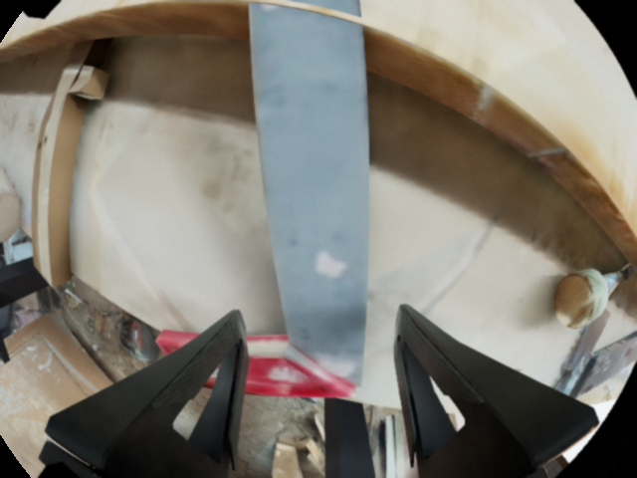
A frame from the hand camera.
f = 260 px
Q1. Which one is closer up, the red handled try square at (307, 237) or the spot at pixel (423, 48)? Answer in JSON.
A1. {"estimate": "spot at pixel (423, 48)"}

Q2. How far does the camera sit from the wooden batten at (55, 247) in millimeters? Answer in JSON.
A2. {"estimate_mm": 115}

Q3. camera to the chisel at (578, 288) distance pls
Measure in millimeters. Answer in JSON.
A3. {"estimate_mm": 111}

